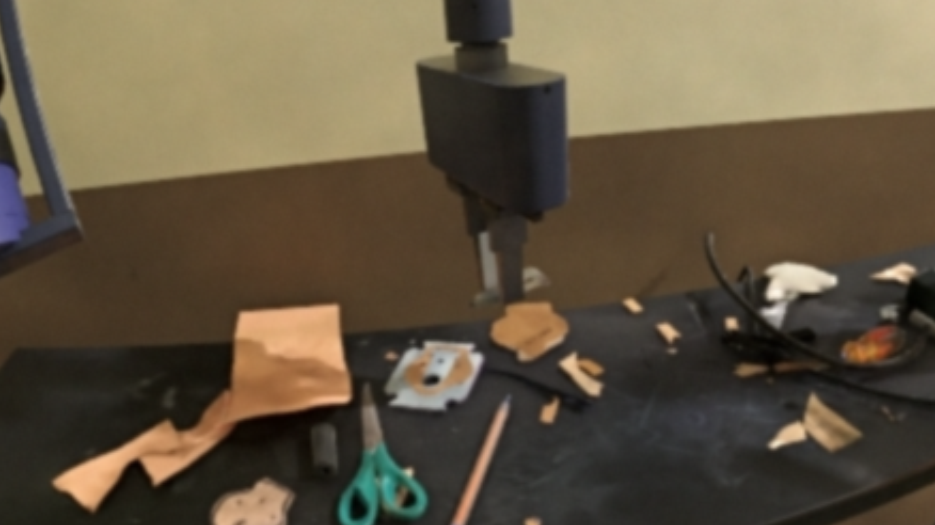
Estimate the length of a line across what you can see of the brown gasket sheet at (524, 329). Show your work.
Physical size ≈ 7.4 cm
Edge pixels: (493, 329), (567, 329)
Size in the image = 567 - 493 = 74 px
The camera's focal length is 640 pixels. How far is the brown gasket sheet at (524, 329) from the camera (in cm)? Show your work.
Distance from the camera = focal length × physical size / size in the image = 640 × 7.4 / 74 = 64.0 cm
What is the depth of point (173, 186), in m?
0.630
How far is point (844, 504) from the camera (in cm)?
38.6
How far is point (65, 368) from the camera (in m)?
0.539
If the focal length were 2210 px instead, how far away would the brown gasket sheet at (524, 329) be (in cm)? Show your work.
Distance from the camera = focal length × physical size / size in the image = 2210 × 7.4 / 74 = 221.0 cm
